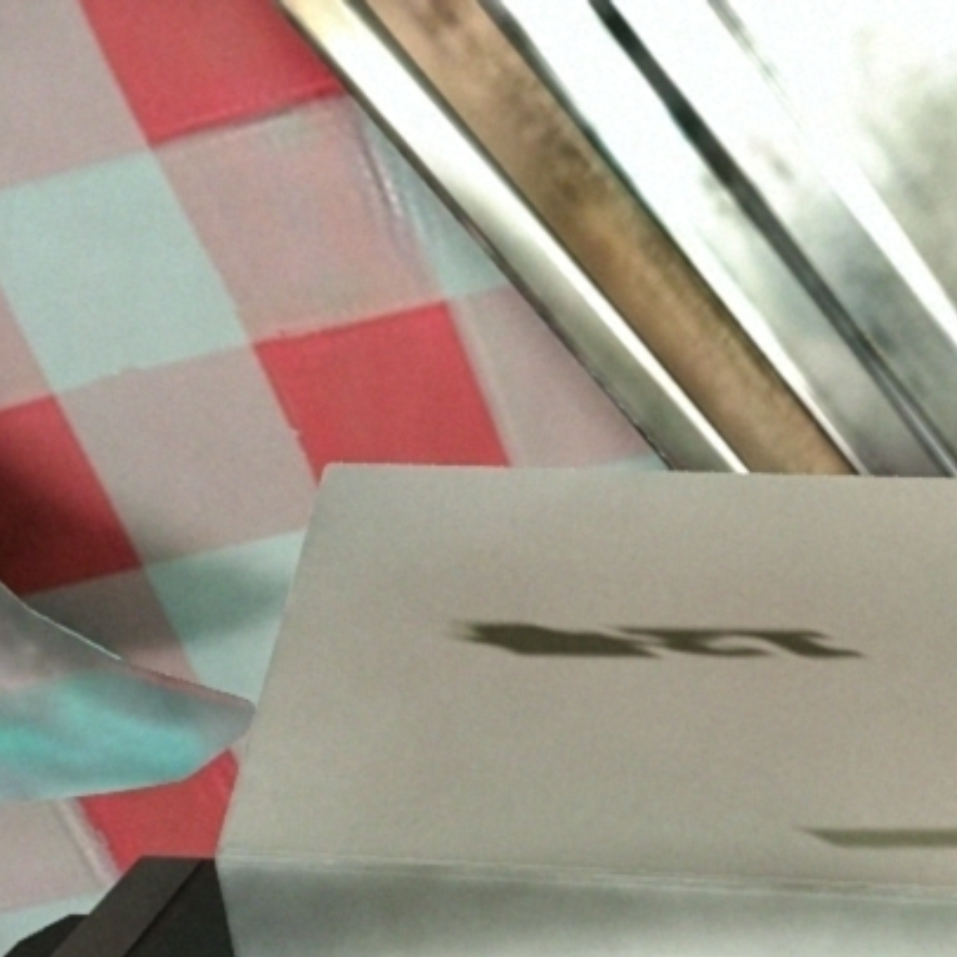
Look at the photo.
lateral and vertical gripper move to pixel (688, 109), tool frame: Left: 0.014 metres; up: 0.073 metres
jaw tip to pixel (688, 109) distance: 0.189 metres
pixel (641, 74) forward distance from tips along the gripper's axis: 0.173 metres
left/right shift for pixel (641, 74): Left: 0.022 metres
